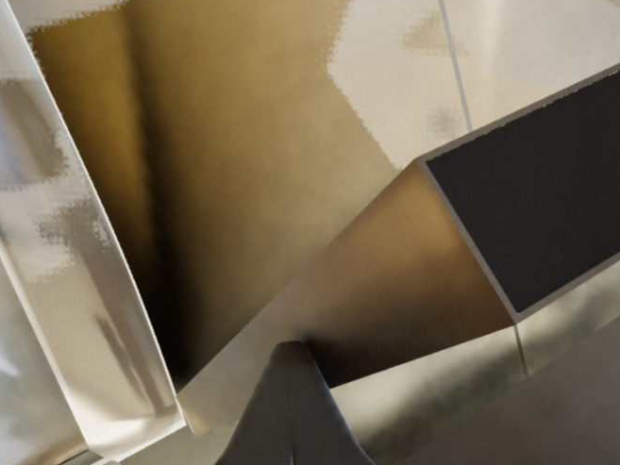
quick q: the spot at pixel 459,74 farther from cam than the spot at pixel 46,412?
yes
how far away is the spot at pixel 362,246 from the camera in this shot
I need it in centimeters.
7.9 cm
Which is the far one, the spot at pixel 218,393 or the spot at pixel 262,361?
the spot at pixel 218,393
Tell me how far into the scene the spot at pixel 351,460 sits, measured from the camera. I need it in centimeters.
7.5 cm
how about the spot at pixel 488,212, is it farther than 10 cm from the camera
no
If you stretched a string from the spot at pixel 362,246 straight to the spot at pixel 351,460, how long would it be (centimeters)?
2.4 cm
